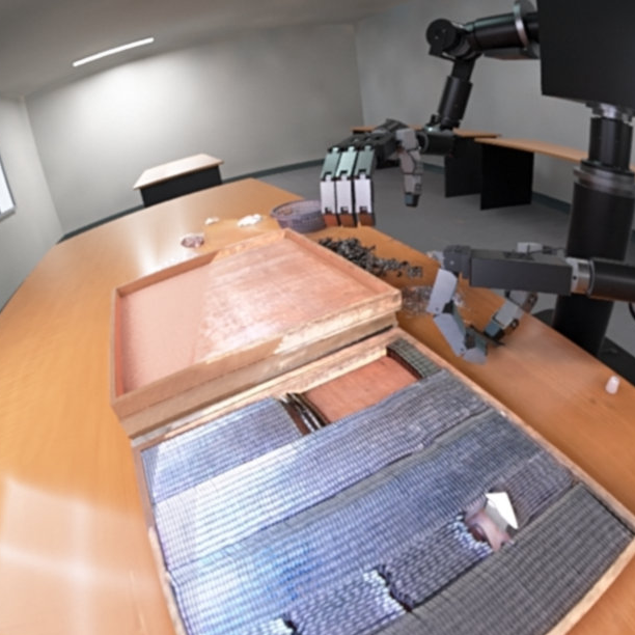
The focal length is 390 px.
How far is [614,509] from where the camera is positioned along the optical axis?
0.812 feet

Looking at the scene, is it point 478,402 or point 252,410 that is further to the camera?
point 252,410

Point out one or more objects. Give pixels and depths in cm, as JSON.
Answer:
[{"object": "empty wooden tray", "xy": [214, 327], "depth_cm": 54.4}]

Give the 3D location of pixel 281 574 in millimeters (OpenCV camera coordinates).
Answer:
(-32, 208, 267)

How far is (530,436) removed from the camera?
13.48 inches

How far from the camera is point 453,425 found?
37.7 cm

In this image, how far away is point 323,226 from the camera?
1076 mm

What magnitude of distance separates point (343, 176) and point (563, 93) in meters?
0.533

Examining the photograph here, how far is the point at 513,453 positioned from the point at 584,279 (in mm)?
227

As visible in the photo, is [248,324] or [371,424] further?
[248,324]

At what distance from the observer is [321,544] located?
0.282m

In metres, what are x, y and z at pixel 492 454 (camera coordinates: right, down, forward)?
(0.171, 0.130, 0.334)

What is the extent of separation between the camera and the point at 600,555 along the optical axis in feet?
0.713

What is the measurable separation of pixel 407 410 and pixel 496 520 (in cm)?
15.6

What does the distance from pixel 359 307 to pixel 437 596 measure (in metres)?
0.346

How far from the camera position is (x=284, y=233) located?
32.53 inches

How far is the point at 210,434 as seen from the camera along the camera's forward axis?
1.357 feet
